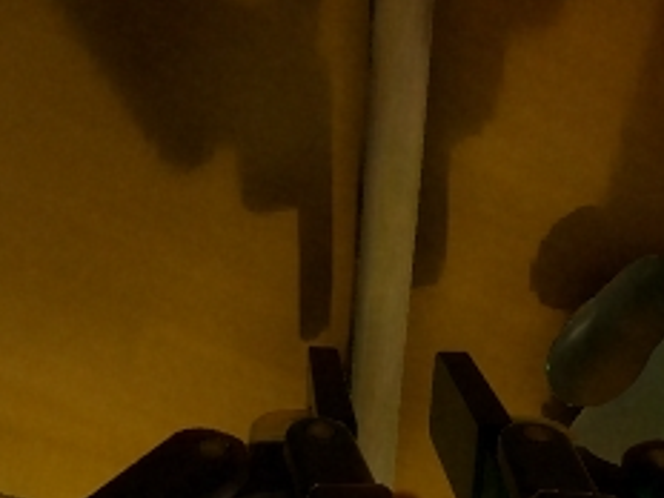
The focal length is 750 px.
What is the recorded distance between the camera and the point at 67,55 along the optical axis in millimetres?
141

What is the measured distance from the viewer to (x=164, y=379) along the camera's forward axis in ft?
0.56

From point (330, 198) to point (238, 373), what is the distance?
0.155 feet

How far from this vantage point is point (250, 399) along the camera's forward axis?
0.595 ft

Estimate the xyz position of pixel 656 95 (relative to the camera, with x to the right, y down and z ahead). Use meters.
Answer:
(0.080, -0.039, 0.196)

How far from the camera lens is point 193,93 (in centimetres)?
15.2

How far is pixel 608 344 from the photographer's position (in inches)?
8.17

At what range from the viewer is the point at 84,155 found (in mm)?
148

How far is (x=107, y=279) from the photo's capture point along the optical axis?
0.16 meters

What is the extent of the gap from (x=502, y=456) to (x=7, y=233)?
0.10 meters

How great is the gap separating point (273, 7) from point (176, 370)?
0.08 meters

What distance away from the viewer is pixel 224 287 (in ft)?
0.56

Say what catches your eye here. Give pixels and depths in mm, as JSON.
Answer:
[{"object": "silver spoon", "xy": [651, 301], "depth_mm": 216}]

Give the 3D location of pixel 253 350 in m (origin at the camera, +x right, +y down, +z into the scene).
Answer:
(-0.020, 0.024, 0.177)
